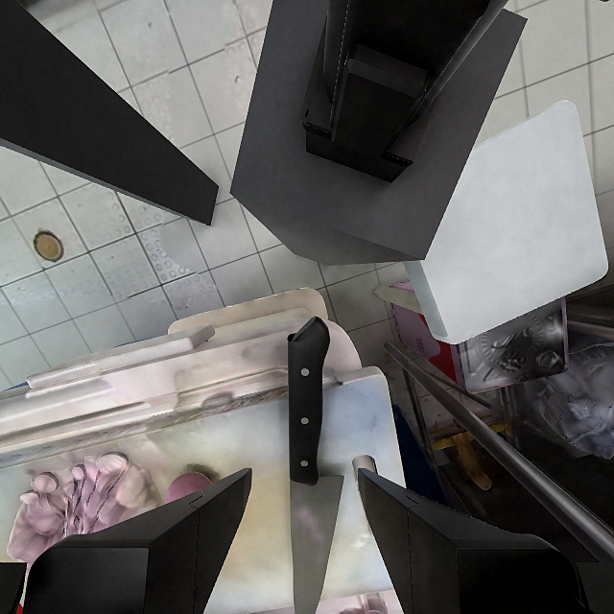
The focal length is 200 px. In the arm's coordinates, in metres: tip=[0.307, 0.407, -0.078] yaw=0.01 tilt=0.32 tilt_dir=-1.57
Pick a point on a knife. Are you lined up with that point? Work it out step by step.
Knife: at (306, 423)
Going straight down, the gripper lands at: (305, 449)
Error right in the picture ≈ 0.001 m
Error up in the picture ≈ 0.021 m
Picture right, in the arm's axes = (cos(yaw), sin(yaw)) = (cos(0.01), sin(0.01)) = (1.000, 0.010)
Picture up, in the arm's axes = (-sin(yaw), cos(yaw)) = (-0.010, 1.000)
Move = error right × picture right + error up × picture up = 0.001 × (1.000, 0.010) + 0.021 × (-0.010, 1.000) = (0.001, 0.021) m
New position = tip + move = (0.307, 0.407) + (0.001, 0.021) = (0.308, 0.428) m
Length of the move = √(0.001² + 0.021²) = 0.021 m
Lined up (within 0.02 m)? 0.021 ≥ 0.02, so no
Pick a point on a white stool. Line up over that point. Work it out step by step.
White stool: at (482, 258)
Going straight down, the gripper lands at: (305, 449)
Error right in the picture ≈ 0.291 m
Error up in the picture ≈ 0.130 m
Picture right, in the arm's axes = (cos(yaw), sin(yaw)) = (cos(0.01), sin(0.01)) = (1.000, 0.010)
Picture up, in the arm's axes = (-sin(yaw), cos(yaw)) = (-0.010, 1.000)
Move = error right × picture right + error up × picture up = 0.291 × (1.000, 0.010) + 0.130 × (-0.010, 1.000) = (0.290, 0.133) m
New position = tip + move = (0.307, 0.407) + (0.290, 0.133) = (0.597, 0.540) m
Length of the move = √(0.290² + 0.133²) = 0.319 m
Lined up to begin with (within 0.02 m)? 0.319 ≥ 0.02, so no
